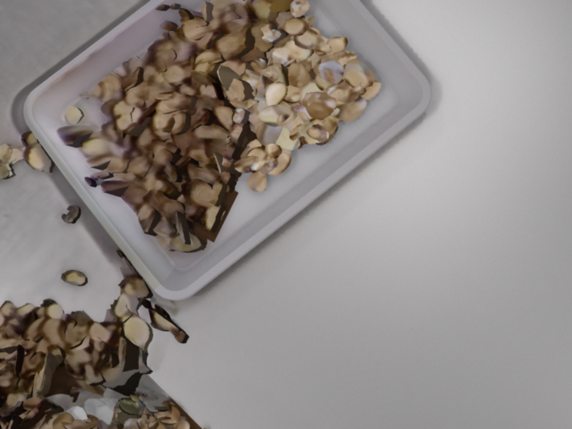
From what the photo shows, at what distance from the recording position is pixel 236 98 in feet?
2.470

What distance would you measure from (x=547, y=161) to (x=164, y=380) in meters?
0.347

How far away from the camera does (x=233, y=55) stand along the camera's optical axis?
76.2 centimetres

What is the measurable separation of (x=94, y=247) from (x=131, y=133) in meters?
0.096

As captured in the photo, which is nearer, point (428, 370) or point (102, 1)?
point (428, 370)

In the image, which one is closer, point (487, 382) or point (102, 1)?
point (487, 382)

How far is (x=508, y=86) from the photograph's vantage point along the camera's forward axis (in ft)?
2.499

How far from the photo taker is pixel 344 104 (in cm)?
75.0

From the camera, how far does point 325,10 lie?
77.5 centimetres

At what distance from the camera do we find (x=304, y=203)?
728mm

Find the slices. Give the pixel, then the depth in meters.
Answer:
[185, 158], 0.750 meters

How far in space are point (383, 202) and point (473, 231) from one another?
2.92 inches

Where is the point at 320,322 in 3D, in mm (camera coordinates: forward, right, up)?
(734, 27, -84)

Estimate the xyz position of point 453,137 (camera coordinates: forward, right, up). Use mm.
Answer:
(756, 134, 62)

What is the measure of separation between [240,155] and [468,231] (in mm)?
189

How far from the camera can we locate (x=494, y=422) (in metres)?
0.716

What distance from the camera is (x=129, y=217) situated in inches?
29.33
